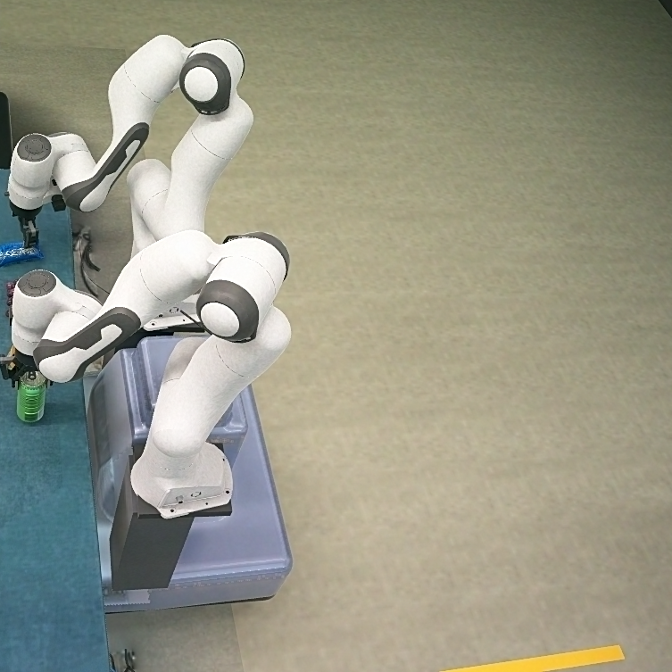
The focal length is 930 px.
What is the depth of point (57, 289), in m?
1.714
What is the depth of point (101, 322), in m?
1.599
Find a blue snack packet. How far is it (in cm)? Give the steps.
Pixel: (3, 251)
Edge pixels: (0, 256), (39, 249)
Span in pixels = √((39 - 0)² + (256 - 249)²) = 40 px
Actual span ≈ 10.3 cm
Depth = focal length · actual span / span in pixels = 930 · 10.3 / 40 = 239.5 cm
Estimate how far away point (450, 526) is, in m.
3.014
